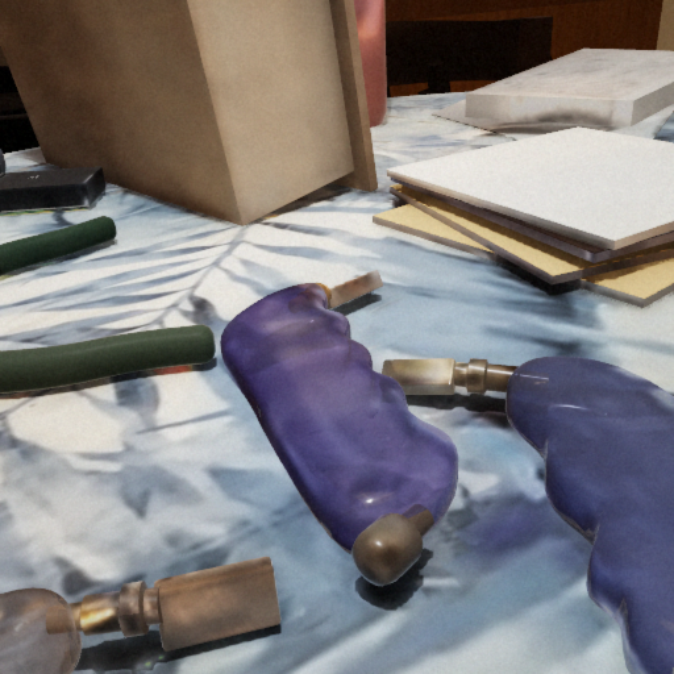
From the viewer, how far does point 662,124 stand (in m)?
0.53

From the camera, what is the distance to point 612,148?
391 millimetres

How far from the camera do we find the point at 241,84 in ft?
1.14

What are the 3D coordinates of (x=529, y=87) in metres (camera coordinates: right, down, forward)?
(0.163, -0.211, 0.596)

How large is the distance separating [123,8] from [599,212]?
25.3 centimetres

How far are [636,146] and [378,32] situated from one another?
25.5cm

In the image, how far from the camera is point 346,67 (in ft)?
1.25

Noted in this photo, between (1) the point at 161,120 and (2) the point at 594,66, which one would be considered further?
(2) the point at 594,66

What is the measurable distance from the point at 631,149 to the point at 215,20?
229 millimetres

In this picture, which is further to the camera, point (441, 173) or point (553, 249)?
point (441, 173)

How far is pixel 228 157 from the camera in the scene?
0.35 meters

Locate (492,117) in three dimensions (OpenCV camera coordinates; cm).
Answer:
(12.9, -18.1, 58.1)

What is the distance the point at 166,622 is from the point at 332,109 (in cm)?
31.6

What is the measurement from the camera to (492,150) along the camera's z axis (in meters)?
0.40

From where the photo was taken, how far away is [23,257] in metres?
0.33

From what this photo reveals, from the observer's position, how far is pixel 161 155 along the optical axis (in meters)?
0.40

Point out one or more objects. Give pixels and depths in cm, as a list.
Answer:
- purple glass cutter [365, 490]: 15.1 cm
- green-handled nipper pliers [103, 350]: 22.9 cm
- white marbled board [606, 83]: 59.3 cm

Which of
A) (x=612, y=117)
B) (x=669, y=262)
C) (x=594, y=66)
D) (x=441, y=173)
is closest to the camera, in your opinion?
(x=669, y=262)
